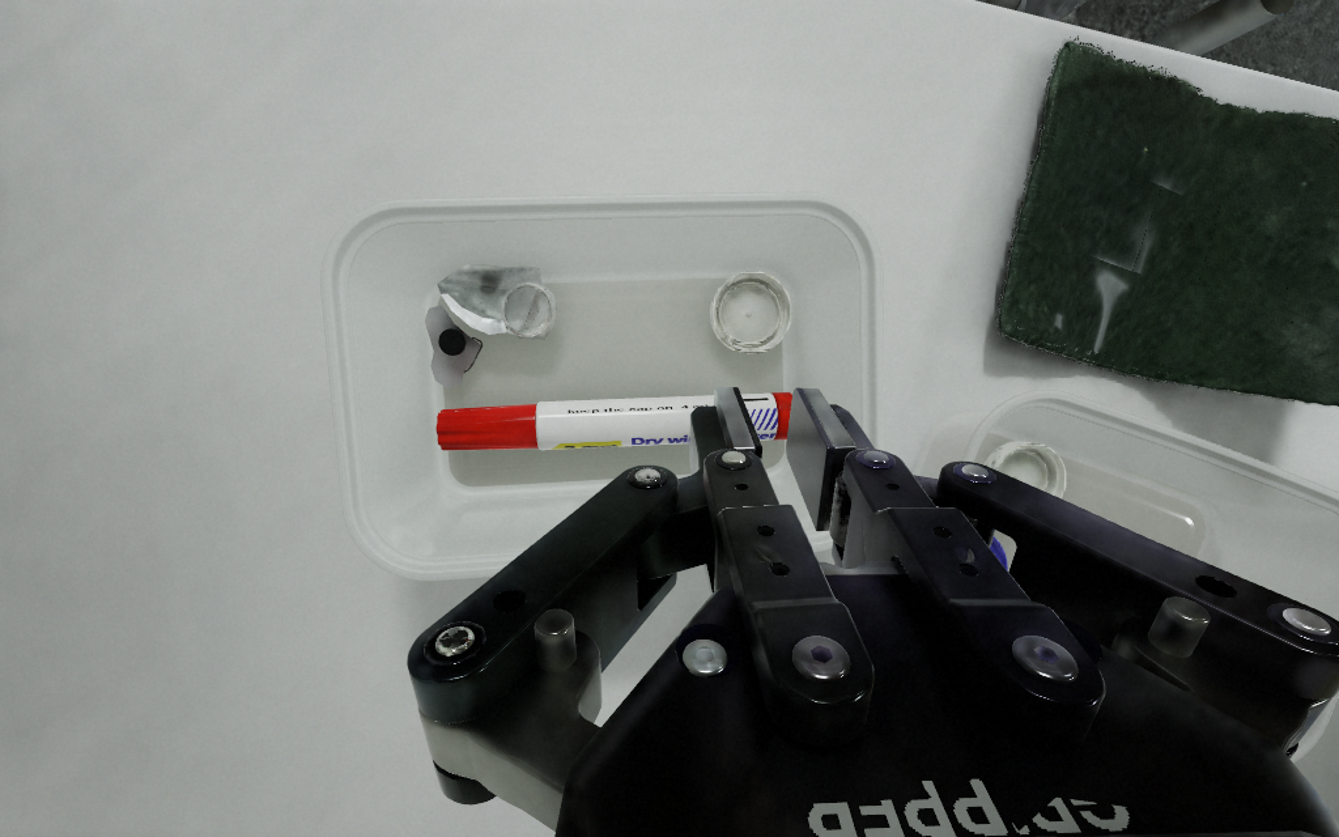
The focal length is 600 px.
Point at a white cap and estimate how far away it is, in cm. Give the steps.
Location: (766, 307)
Edge pixels: (751, 271), (751, 354)
Size in the image = 354 - 271 = 83 px
Physical size ≈ 3.2 cm
Distance = focal length · physical size / size in the image = 600 · 3.2 / 83 = 23.1 cm
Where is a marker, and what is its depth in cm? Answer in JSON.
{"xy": [642, 413], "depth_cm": 22.3}
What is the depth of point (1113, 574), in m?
0.095
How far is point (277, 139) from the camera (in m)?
0.220
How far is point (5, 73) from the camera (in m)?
0.210
